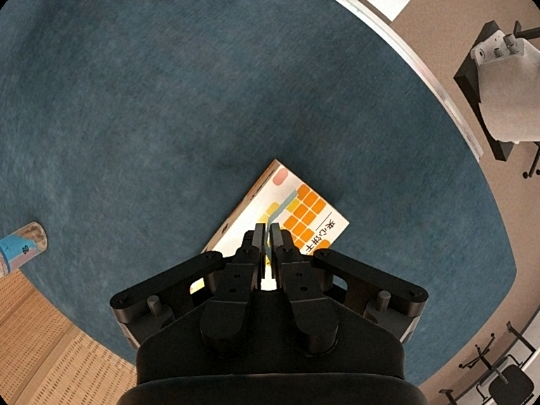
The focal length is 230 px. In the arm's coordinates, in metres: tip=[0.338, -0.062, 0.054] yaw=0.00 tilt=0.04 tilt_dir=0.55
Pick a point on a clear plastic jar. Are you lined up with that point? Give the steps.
Clear plastic jar: pixel (17, 256)
Where the gripper would land: (265, 215)
Error right in the image ≈ -0.367 m
Error up in the image ≈ -0.051 m
Image right, in the arm's axes = (cos(yaw), sin(yaw)) = (cos(0.00), sin(0.00)) = (1.000, 0.000)
Image up, in the arm's axes = (-sin(yaw), cos(yaw)) = (0.000, 1.000)
Move = error right * image right + error up * image up = -0.367 * (1.000, 0.000) + (-0.051) * (0.000, 1.000) = (-0.367, -0.051) m
New position = tip + move = (0.338, -0.062) + (-0.367, -0.051) = (-0.029, -0.113) m
Length of the move = sqrt((-0.367)^2 + (-0.051)^2) = 0.371 m
Lined up (within 0.02 m)? 0.371 >= 0.02, so no
